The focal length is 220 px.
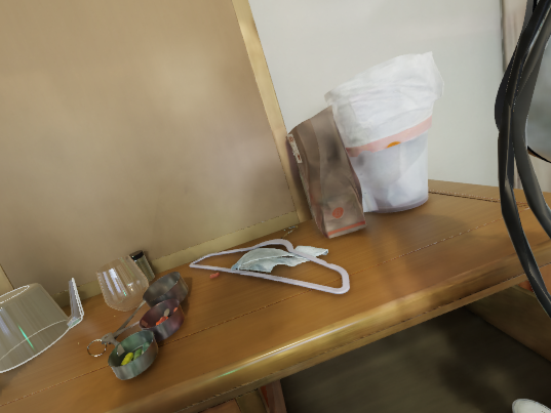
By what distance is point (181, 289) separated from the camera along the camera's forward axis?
0.448 meters

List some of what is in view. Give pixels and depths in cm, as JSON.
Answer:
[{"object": "brown paper bag", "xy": [312, 141], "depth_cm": 51.1}, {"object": "pale blue cloth", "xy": [256, 262], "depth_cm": 50.4}, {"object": "clear stemless glass", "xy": [117, 295], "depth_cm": 44.8}, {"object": "steel measuring cups", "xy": [159, 298], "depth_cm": 41.7}]

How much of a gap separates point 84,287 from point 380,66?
0.920 meters

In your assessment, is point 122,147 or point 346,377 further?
point 122,147

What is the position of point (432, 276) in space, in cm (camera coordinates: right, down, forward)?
(22.8, 10.2, 34.3)

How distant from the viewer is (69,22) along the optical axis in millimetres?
500

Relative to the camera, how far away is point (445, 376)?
44.0 cm

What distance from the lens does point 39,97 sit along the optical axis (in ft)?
1.676

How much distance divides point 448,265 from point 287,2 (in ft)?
2.605

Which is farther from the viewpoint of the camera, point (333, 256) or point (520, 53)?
point (333, 256)

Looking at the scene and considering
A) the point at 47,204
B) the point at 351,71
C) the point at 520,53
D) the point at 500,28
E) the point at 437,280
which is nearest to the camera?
the point at 520,53

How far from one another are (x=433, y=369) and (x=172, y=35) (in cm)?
95.4

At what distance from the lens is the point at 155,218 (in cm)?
60.6

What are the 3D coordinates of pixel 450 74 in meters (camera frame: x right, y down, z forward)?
(0.606, -0.463, 0.809)

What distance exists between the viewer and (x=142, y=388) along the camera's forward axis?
0.287 metres

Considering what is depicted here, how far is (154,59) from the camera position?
1.791ft

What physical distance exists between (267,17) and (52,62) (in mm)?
583

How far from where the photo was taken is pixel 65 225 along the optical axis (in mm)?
565
